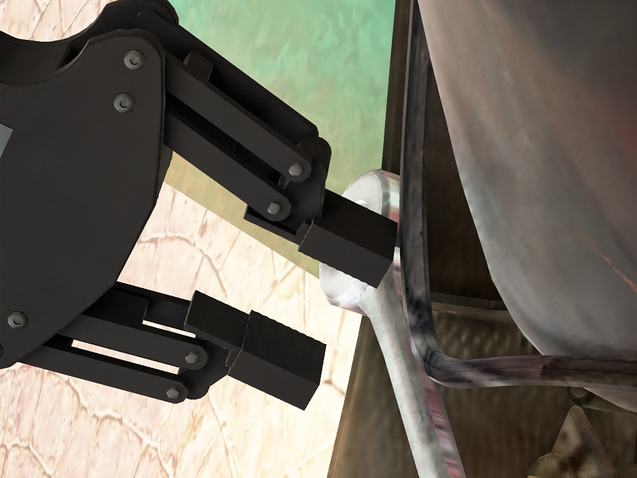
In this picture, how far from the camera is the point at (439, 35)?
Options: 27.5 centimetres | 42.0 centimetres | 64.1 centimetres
42.0 centimetres

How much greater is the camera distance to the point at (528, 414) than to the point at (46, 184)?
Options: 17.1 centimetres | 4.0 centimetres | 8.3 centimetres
8.3 centimetres

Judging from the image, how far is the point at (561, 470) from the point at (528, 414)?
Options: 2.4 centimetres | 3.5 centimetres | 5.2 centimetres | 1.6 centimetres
3.5 centimetres

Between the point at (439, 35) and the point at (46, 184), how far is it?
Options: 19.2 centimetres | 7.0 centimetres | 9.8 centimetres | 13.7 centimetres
9.8 centimetres

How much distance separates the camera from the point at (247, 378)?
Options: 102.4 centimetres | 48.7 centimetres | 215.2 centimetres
48.7 centimetres

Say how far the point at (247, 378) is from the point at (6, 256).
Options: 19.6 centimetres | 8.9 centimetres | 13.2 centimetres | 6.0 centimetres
6.0 centimetres

